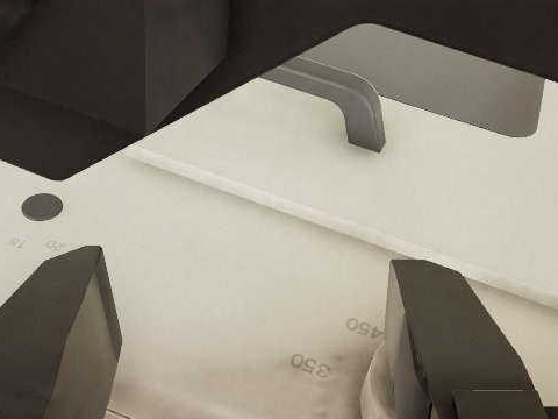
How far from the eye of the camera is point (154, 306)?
175 millimetres

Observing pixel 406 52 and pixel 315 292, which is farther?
pixel 406 52

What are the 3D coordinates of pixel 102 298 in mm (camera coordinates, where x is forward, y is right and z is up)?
(121, -32, -16)

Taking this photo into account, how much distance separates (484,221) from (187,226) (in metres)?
0.093

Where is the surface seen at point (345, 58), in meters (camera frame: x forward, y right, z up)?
(0.273, 0.028, 0.062)

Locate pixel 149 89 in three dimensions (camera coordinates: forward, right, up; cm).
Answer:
(4.2, -0.8, 0.8)

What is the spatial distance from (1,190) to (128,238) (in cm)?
4.3

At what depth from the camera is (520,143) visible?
0.795 feet

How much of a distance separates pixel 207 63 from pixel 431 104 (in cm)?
21.8

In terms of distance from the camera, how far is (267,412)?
0.156 metres

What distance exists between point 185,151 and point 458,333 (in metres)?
0.133

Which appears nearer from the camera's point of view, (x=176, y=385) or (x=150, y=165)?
(x=176, y=385)

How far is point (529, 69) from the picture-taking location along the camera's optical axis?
0.043 meters

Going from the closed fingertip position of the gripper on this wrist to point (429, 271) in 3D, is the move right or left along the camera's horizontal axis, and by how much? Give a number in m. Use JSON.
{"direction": "right", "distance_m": 0.032}

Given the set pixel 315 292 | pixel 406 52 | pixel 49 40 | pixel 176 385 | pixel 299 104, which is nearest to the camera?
pixel 49 40

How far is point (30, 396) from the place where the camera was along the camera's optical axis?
9.3 cm

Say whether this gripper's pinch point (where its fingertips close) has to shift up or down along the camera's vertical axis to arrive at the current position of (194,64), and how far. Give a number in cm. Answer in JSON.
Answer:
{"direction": "up", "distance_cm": 2.6}

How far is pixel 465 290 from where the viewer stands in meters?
0.112

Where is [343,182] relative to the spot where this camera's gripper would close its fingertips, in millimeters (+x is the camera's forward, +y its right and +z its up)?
(84, 26, 24)

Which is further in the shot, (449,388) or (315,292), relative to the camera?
(315,292)

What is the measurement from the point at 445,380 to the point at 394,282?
0.027 meters

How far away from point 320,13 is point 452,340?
2.68 inches

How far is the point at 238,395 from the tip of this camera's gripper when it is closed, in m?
0.041

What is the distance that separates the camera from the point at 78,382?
106 mm

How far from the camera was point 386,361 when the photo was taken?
155mm

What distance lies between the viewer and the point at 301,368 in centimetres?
16.6

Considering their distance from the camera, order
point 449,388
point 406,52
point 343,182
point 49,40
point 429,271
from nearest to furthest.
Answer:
point 49,40
point 449,388
point 429,271
point 343,182
point 406,52
